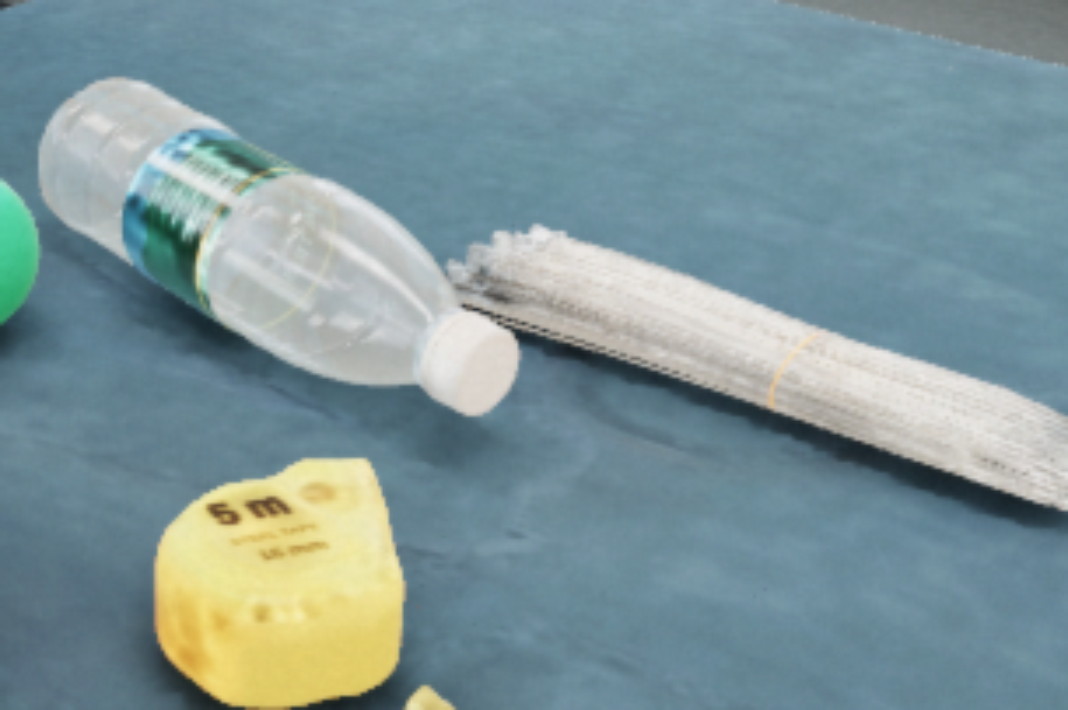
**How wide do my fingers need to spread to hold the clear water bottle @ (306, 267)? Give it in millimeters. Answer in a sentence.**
I'd estimate 62 millimeters.

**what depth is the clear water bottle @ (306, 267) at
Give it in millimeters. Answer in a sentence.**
The depth is 572 millimeters.

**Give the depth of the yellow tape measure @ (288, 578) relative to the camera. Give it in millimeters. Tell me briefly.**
About 441 millimeters.

